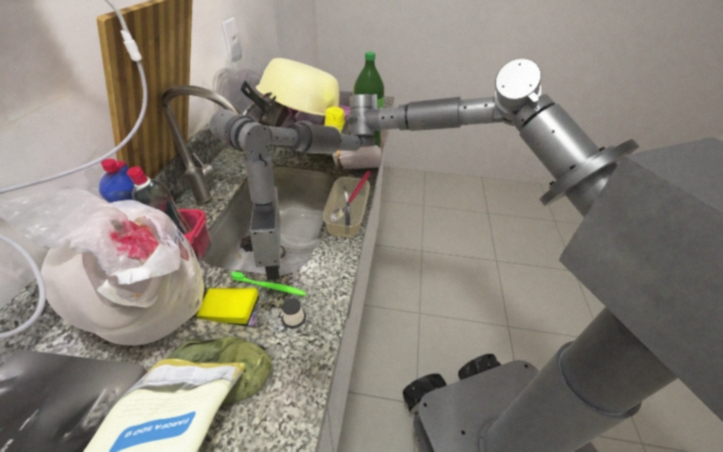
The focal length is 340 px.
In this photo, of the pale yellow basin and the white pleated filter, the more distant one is the pale yellow basin.
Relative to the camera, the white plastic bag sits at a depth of fifty-four centimetres.
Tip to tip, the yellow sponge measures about eleven centimetres.
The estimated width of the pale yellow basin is twenty-seven centimetres.
